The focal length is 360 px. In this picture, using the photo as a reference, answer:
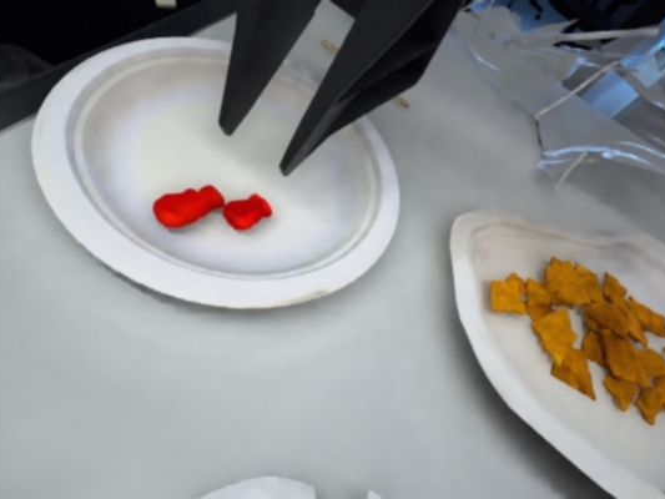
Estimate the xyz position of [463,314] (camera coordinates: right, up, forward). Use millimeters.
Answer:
(54, -27, 151)

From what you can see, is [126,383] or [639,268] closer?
[126,383]

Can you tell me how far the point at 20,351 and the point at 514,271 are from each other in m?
0.21

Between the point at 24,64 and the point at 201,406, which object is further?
the point at 24,64

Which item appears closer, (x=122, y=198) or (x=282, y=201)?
(x=122, y=198)

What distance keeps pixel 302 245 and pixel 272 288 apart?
0.04 m

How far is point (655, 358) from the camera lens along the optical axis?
200 millimetres

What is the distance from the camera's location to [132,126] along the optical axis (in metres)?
0.16

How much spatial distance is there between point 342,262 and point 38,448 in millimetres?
108

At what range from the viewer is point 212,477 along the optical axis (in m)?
0.11

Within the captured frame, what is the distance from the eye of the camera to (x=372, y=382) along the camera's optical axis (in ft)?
0.47

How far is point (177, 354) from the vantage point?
0.12m

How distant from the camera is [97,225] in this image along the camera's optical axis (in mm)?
119

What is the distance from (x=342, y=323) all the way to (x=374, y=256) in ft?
0.10

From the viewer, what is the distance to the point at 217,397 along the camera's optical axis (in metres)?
0.12

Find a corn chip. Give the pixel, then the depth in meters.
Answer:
[645, 401], 0.183 meters

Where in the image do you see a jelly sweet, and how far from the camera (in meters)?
(197, 208), 0.143 meters

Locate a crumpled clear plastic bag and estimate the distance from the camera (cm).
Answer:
(645, 99), 28.7 cm

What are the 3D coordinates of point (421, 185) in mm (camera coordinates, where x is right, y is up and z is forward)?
(53, 38, 215)

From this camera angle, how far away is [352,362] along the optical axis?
5.65 inches
